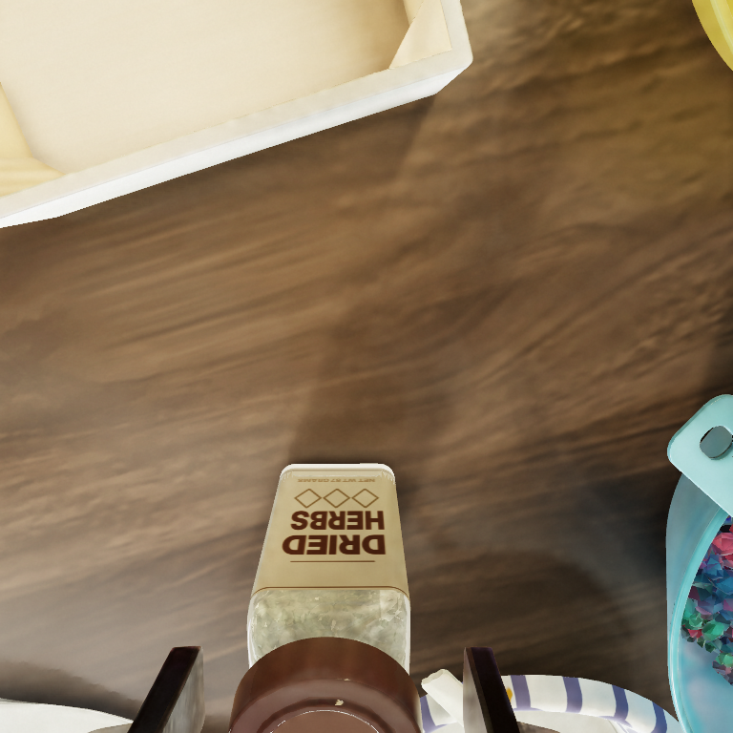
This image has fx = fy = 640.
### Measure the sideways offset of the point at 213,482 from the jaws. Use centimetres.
The arm's lateral step to align the jaws with the point at 213,482 is 4.8 cm to the left.

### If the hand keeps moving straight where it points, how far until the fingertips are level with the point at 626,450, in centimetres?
To be level with the point at 626,450, the gripper must still advance 7.6 cm.

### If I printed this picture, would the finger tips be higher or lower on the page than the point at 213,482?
The finger tips are lower in the picture.

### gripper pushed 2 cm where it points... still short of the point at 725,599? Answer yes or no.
yes

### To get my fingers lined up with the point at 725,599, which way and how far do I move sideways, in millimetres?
Taken left-right from the claw, the point at 725,599 is located 126 mm to the right.

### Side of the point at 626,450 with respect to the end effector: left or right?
Horizontally, the point at 626,450 is offset from the gripper to the right.

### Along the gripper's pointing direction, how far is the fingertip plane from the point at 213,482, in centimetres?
Along the gripper's pointing direction, the point at 213,482 lies ahead of the fingertips by 7.5 cm.

